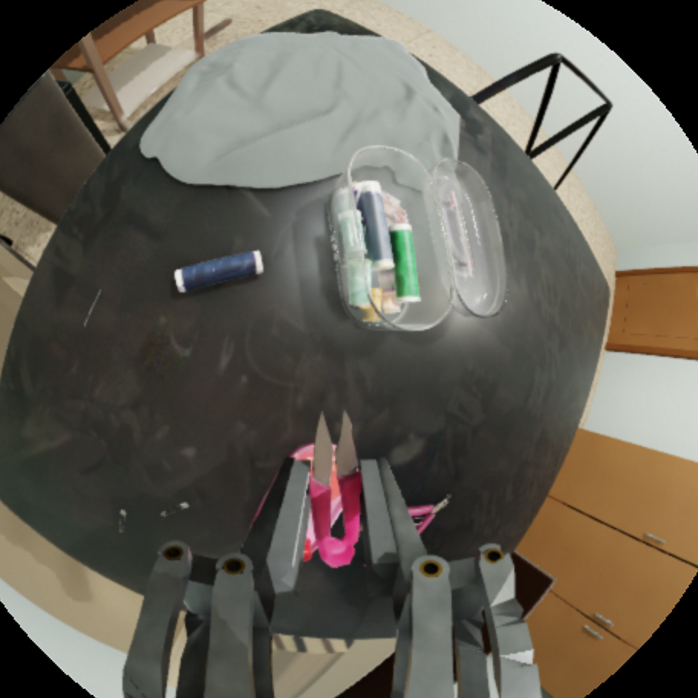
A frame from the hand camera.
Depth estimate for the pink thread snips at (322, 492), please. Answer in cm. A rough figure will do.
12

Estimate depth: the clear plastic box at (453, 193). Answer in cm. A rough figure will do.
20

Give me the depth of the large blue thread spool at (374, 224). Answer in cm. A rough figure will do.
18

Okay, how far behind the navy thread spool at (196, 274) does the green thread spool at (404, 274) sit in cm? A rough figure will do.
3

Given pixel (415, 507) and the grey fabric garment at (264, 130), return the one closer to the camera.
grey fabric garment at (264, 130)

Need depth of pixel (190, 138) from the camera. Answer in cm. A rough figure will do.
16

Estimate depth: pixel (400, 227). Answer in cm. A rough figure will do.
19

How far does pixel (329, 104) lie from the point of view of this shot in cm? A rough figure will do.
19

